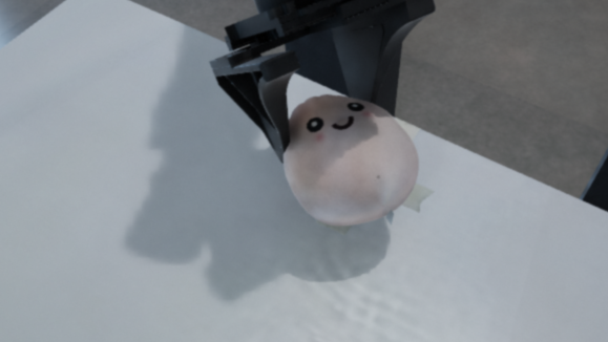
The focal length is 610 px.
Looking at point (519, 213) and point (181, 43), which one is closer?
point (519, 213)

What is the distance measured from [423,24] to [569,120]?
1.583 feet

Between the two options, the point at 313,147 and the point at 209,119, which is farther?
the point at 209,119

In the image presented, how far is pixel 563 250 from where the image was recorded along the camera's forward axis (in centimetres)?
45.3

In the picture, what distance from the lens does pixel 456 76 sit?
5.244 ft

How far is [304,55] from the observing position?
0.98 m

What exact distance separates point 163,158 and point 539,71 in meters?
1.32

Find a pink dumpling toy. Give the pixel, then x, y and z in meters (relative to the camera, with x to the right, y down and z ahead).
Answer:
[342, 180], at (0.024, 0.006, 0.386)

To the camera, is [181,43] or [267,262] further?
[181,43]

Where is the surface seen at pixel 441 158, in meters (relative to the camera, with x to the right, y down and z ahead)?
(0.114, -0.010, 0.509)

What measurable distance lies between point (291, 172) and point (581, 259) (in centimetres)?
22.5

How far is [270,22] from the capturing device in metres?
0.34

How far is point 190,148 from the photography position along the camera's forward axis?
0.53m

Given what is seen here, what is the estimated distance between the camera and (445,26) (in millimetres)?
1715

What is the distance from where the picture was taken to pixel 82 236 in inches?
18.91

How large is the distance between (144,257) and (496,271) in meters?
0.26

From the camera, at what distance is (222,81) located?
1.352 feet

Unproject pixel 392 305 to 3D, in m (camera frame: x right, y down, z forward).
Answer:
(0.063, 0.096, 0.433)
